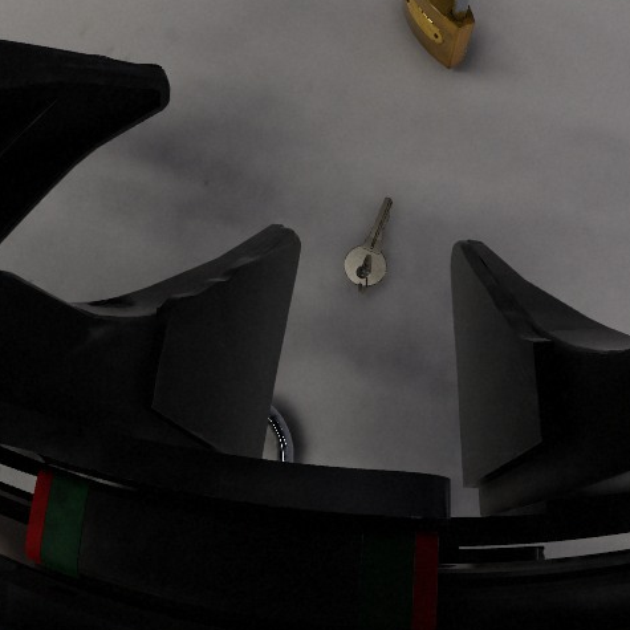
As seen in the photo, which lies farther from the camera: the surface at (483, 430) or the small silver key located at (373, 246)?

The small silver key located at (373, 246).

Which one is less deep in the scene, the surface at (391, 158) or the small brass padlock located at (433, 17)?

The small brass padlock located at (433, 17).

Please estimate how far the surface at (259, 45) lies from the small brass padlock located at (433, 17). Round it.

10 cm.

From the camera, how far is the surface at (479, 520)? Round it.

7 cm.

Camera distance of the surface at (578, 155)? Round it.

22 cm.

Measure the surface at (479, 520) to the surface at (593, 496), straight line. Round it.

2 cm.

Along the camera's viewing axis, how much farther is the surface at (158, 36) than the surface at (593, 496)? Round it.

17 cm.

